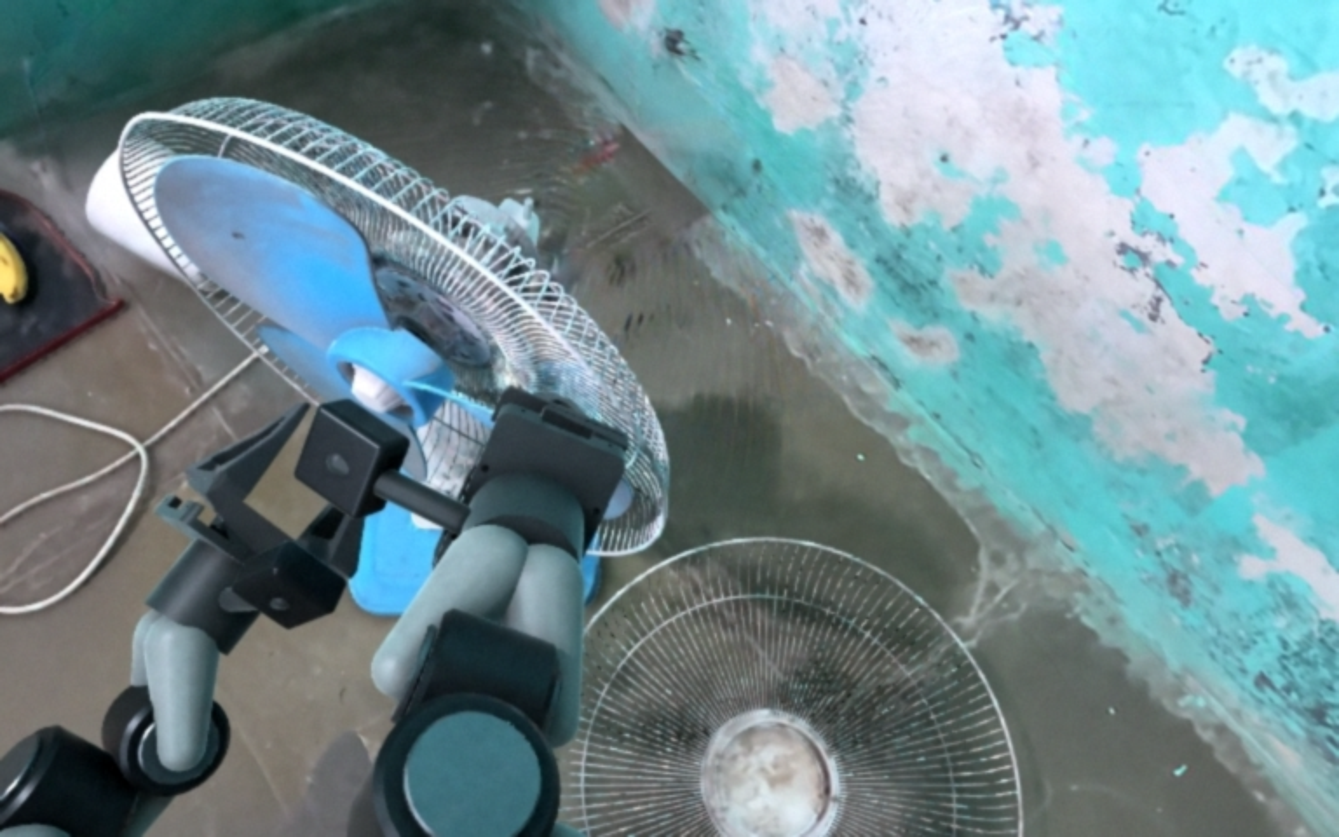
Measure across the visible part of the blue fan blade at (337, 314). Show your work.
Actual span ≈ 20.3 cm
Edges: (194, 155), (430, 418)
Span in the image = √((430 − 194)² + (418 − 155)²) = 353 px
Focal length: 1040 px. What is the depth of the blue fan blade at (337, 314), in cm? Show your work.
Distance from the camera = focal length × actual span ÷ span in the image = 1040 × 20.3 ÷ 353 = 59.8 cm
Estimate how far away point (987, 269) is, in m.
0.939
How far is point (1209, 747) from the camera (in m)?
0.993
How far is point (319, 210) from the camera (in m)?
0.542
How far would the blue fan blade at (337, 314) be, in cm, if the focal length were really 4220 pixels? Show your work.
Distance from the camera = focal length × actual span ÷ span in the image = 4220 × 20.3 ÷ 353 = 242.7 cm
